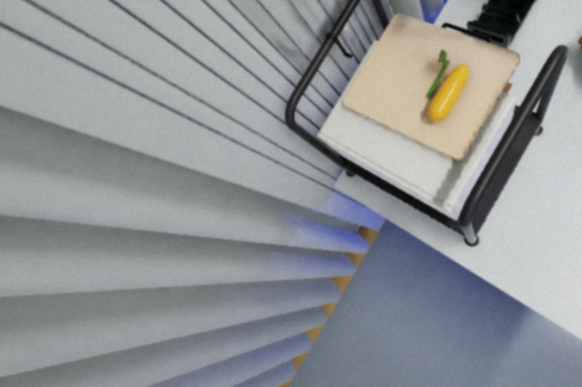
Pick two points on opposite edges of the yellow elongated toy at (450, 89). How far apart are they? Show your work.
Physical size ≈ 12.3 cm
Edges: (432, 120), (466, 64)
Size in the image = sqrt((466 - 432)^2 + (120 - 64)^2) = 66 px
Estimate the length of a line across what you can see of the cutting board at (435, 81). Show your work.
Physical size ≈ 27.2 cm
Edges: (374, 48), (491, 111)
Size in the image = sqrt((491 - 374)^2 + (111 - 48)^2) = 133 px
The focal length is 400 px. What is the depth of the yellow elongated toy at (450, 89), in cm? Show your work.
Distance = focal length * physical size / size in the image = 400 * 12.3 / 66 = 74.5 cm
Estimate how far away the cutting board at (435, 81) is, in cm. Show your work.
Distance = focal length * physical size / size in the image = 400 * 27.2 / 133 = 81.8 cm
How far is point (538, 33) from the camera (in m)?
1.078
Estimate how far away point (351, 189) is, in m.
1.156
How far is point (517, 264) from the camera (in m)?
0.950
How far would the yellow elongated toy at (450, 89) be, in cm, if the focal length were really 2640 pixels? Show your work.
Distance = focal length * physical size / size in the image = 2640 * 12.3 / 66 = 492.0 cm
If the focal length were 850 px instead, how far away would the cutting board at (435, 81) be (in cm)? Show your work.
Distance = focal length * physical size / size in the image = 850 * 27.2 / 133 = 173.8 cm
